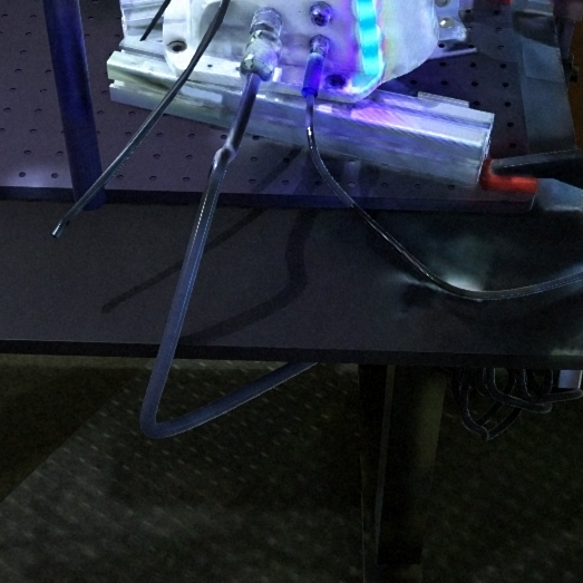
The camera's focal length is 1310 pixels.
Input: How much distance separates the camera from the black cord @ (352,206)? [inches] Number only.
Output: 37.3
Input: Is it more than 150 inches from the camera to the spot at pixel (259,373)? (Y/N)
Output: N.
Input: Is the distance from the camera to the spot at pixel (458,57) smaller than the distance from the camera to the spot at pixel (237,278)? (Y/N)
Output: N.
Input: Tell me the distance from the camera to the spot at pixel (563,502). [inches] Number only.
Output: 67.0
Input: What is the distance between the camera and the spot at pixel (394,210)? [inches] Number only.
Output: 39.5
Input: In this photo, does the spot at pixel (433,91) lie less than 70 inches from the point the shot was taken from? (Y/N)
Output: Y.
